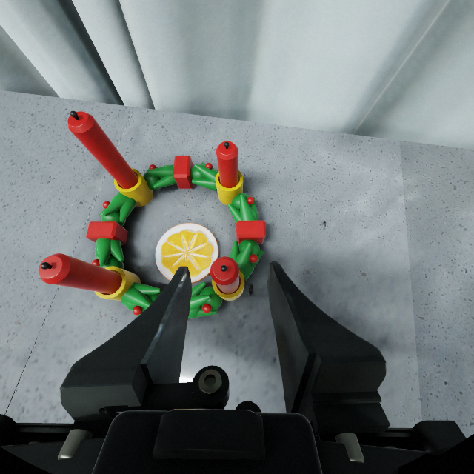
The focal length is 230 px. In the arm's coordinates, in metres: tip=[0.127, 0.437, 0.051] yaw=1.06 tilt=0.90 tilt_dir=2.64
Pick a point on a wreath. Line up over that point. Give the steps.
Wreath: pixel (206, 175)
Spot straight below the gripper: (232, 283)
Gap right in the image: about -0.024 m
Gap up in the image: about 0.096 m
Image right, in the arm's axes = (cos(yaw), sin(yaw)) = (cos(1.06), sin(1.06)) = (0.489, 0.872)
Image up, in the arm's axes = (-sin(yaw), cos(yaw)) = (-0.872, 0.489)
Move = gap right * image right + gap up * image up = -0.024 * (0.489, 0.872) + 0.096 * (-0.872, 0.489) = (-0.095, 0.026) m
Goal = tip + move = (0.127, 0.437) + (-0.095, 0.026) = (0.032, 0.463) m
Distance to move = sqrt((-0.095)^2 + 0.026^2) = 0.098 m
Lined up before the move (within 0.02 m)? 0.098 >= 0.02, so no
